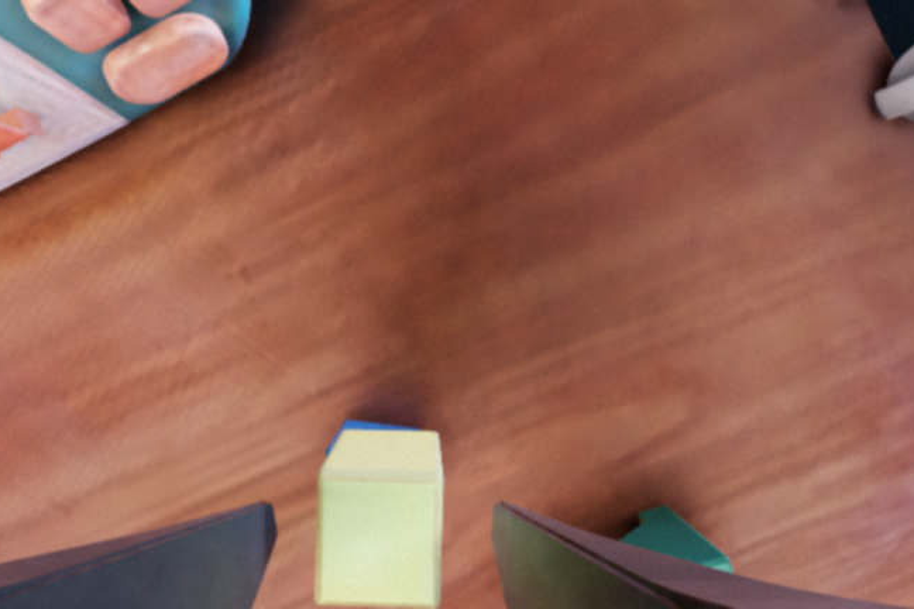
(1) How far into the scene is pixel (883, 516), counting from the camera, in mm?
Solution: About 142 mm.
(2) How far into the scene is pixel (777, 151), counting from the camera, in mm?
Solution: About 141 mm.
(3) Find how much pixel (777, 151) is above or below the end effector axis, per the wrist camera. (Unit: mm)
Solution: Up 85 mm.
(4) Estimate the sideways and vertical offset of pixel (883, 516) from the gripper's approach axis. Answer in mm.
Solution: Right 182 mm, then down 42 mm.
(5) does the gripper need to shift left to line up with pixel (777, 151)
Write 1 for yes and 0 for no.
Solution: 0
